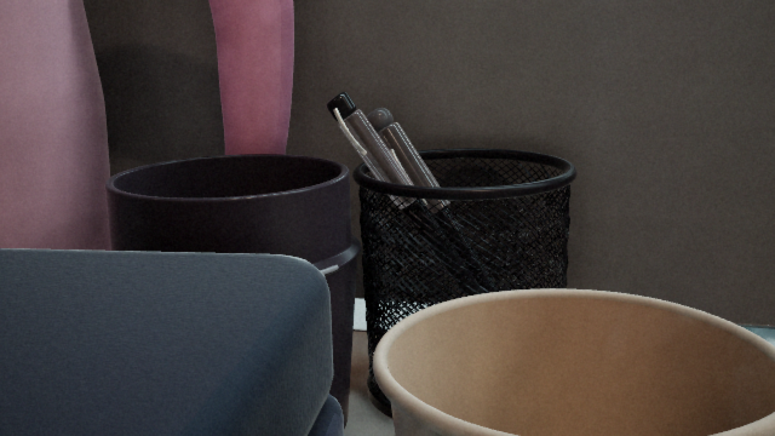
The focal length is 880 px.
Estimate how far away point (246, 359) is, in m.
0.190
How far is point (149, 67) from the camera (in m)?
0.423
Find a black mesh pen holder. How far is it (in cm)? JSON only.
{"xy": [437, 154], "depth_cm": 38.3}
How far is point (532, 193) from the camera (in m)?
0.309
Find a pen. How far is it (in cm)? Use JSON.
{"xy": [337, 107], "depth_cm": 33.1}
